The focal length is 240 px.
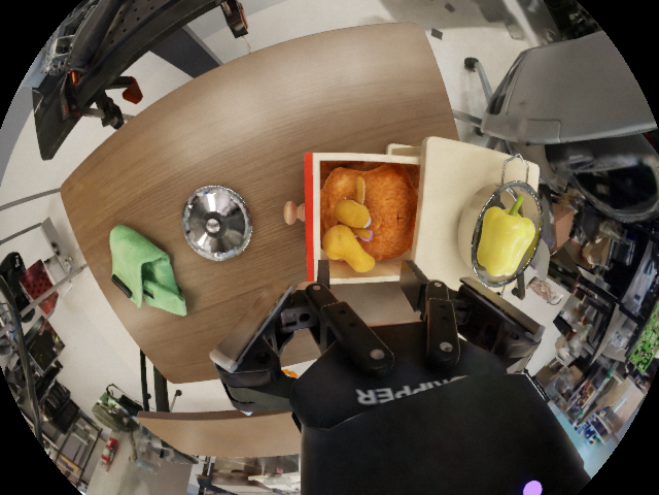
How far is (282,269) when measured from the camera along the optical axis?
31.2 centimetres

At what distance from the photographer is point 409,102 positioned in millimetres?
250

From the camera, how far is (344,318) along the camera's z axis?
0.092m

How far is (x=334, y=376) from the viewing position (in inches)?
2.82

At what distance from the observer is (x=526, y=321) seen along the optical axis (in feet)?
0.267

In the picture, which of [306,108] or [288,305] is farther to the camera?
[306,108]

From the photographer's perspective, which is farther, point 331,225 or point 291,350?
point 291,350

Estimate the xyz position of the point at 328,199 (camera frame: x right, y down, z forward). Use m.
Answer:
(0.000, -0.043, 0.215)

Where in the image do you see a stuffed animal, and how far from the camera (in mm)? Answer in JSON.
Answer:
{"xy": [339, 238], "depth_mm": 202}

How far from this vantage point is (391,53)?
0.737ft

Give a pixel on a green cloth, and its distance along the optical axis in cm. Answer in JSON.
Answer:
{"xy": [142, 273], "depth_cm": 28.3}

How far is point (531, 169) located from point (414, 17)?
114.3cm

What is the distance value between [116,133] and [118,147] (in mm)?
22

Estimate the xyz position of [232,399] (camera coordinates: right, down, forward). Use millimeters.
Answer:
(-38, 59, 75)

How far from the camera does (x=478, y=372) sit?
6.7cm

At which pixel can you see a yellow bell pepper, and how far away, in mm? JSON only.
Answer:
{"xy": [508, 238], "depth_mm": 157}

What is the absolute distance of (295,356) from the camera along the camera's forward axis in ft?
1.211

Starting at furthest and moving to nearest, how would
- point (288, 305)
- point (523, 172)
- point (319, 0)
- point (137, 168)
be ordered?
point (319, 0), point (137, 168), point (523, 172), point (288, 305)

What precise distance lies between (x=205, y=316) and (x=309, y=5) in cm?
121.1

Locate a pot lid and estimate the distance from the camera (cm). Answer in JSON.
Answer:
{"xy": [207, 221], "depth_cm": 27.3}
